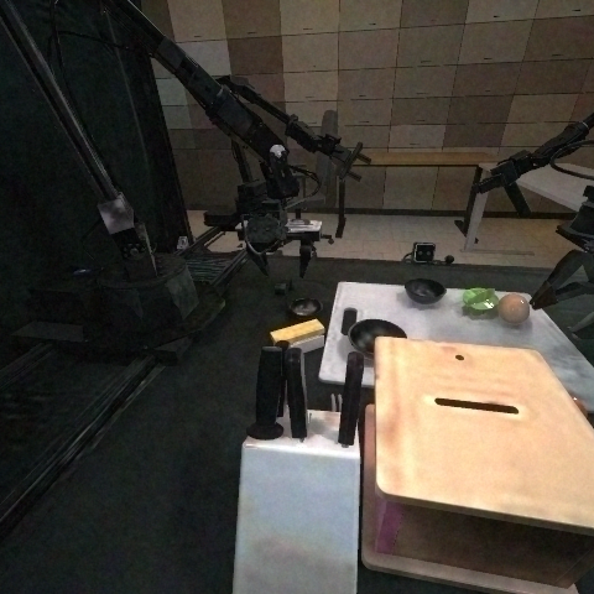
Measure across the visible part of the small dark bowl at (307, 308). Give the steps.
Actual span ~ 5.8 cm
Opposite edges: (289, 308), (322, 308)
Span in the image = 322 - 289 = 33 px
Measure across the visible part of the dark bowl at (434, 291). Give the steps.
Actual span ~ 7.2 cm
Opposite edges: (406, 292), (446, 292)
Span in the image = 446 - 406 = 40 px
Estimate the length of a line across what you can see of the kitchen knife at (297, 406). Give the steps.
Actual span ~ 5.6 cm
Opposite edges: (293, 347), (300, 440)
Span in the image = sqrt((300 - 293)**2 + (440 - 347)**2) = 93 px
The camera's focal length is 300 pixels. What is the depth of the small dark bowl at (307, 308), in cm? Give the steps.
Distance from the camera = focal length * actual span / span in the image = 300 * 5.8 / 33 = 52.7 cm
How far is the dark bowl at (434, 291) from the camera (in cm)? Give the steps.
Distance from the camera = focal length * actual span / span in the image = 300 * 7.2 / 40 = 54.0 cm
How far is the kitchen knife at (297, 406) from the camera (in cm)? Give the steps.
Distance from the camera = focal length * actual span / span in the image = 300 * 5.6 / 93 = 18.1 cm
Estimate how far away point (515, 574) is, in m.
0.21
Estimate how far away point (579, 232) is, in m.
0.79
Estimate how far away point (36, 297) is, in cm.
47.3
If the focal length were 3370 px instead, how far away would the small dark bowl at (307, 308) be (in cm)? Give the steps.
Distance from the camera = focal length * actual span / span in the image = 3370 * 5.8 / 33 = 592.3 cm
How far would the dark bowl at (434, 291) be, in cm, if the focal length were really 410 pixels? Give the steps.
Distance from the camera = focal length * actual span / span in the image = 410 * 7.2 / 40 = 73.8 cm
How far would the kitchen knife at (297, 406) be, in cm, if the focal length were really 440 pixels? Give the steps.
Distance from the camera = focal length * actual span / span in the image = 440 * 5.6 / 93 = 26.5 cm
